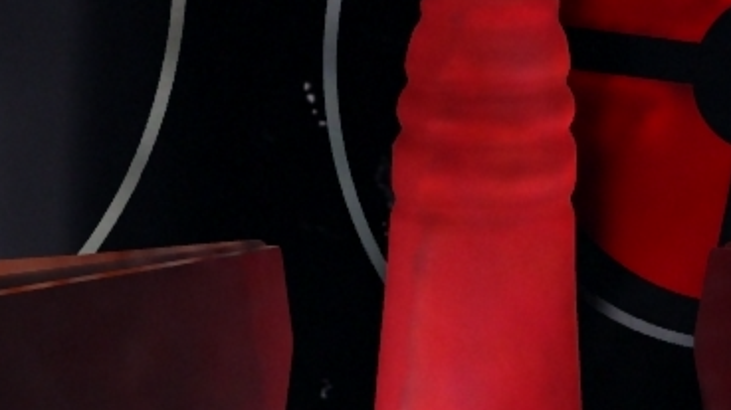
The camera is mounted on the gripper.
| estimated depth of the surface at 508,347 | 5 inches |
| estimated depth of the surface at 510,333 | 5 inches |
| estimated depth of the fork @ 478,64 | 5 inches |
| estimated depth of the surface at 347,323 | 6 inches |
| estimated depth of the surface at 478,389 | 5 inches |
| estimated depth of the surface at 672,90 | 5 inches |
